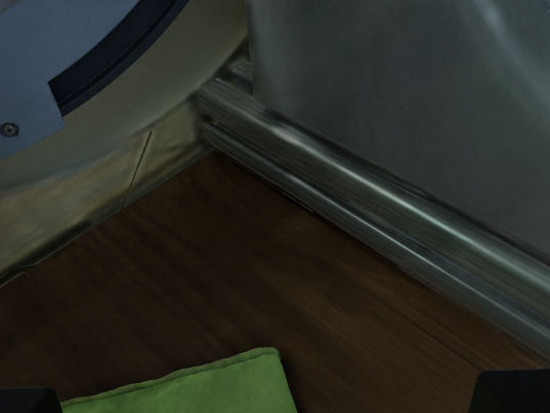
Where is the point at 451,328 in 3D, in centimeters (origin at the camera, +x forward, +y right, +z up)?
(19.7, 7.1, -4.9)

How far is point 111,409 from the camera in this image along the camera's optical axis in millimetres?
177

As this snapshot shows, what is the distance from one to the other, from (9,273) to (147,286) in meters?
0.065

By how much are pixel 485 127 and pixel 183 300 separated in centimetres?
13.7

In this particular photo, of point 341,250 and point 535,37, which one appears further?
point 341,250

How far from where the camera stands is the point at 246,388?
17.9 centimetres

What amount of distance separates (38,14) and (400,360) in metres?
0.164

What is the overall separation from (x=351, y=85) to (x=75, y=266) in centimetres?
14.6

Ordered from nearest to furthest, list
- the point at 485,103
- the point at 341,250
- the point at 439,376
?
the point at 485,103
the point at 439,376
the point at 341,250

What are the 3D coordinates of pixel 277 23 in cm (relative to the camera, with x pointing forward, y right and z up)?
(19.8, 0.1, 7.4)

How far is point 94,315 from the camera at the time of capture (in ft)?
0.687

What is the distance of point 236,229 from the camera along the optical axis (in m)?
0.237

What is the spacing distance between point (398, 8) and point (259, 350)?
12.8 cm

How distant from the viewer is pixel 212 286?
0.216m

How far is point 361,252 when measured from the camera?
22.5 centimetres

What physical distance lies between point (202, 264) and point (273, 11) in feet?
0.368

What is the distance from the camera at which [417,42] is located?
157 millimetres

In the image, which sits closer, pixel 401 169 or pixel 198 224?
pixel 401 169

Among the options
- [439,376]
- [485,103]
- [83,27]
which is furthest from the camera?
[439,376]

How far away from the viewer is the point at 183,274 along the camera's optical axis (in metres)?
0.221

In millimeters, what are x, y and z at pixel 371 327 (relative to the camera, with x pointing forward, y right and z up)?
(199, 39, -49)

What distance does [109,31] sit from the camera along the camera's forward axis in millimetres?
132

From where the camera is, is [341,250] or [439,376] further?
[341,250]
